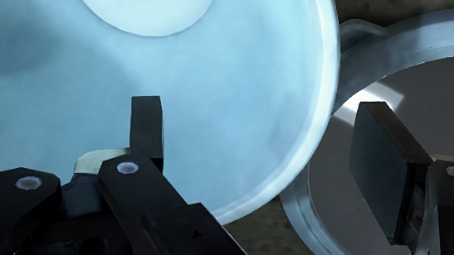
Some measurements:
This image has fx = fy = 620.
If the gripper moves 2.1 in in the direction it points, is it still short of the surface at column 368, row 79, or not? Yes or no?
Yes.

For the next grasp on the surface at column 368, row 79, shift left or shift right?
right

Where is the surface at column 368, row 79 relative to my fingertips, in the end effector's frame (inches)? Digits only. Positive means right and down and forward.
(2.6, 0.9, 3.6)

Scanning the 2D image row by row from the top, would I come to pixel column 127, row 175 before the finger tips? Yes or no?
No.

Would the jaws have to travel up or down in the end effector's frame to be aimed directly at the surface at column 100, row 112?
down

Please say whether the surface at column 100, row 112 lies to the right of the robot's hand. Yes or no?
No.

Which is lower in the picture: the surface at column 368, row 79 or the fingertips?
The fingertips.

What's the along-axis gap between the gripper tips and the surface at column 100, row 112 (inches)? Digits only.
4.6

